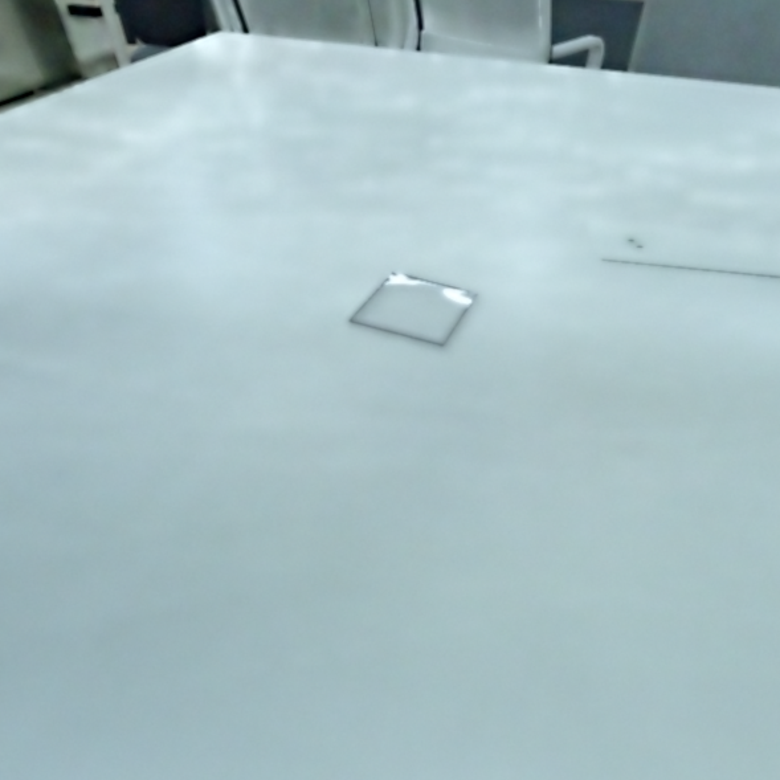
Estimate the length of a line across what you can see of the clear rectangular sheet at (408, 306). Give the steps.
Physical size ~ 4.9 cm
Opposite edges: (368, 296), (462, 320)
Size in the image = sqrt((462 - 368)**2 + (320 - 296)**2) = 97 px
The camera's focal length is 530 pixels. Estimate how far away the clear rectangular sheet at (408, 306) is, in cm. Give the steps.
Depth = focal length * physical size / size in the image = 530 * 4.9 / 97 = 26.8 cm
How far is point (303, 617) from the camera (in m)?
0.143
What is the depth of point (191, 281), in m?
0.264
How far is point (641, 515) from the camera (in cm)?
17.7
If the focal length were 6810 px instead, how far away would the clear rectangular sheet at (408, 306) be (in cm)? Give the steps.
Depth = focal length * physical size / size in the image = 6810 * 4.9 / 97 = 344.0 cm
